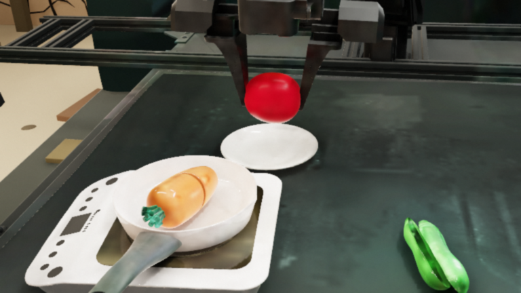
> Tell me the width of the orange toy vegetable at (x=178, y=207) in the real world.
Looks like 1.3 inches.
> Tell me the width of the red toy tomato in the real world.
Looks like 2.1 inches.
> From end to end, how long is the orange toy vegetable at (x=178, y=207)?
around 2.1 inches
> Which sits further from the lens, the green toy vegetable at (x=458, y=274) or the red toy tomato?
The red toy tomato sits farther back.
> If I'm looking through this camera, how far away is the white round plate?
Roughly 25.3 inches from the viewpoint.
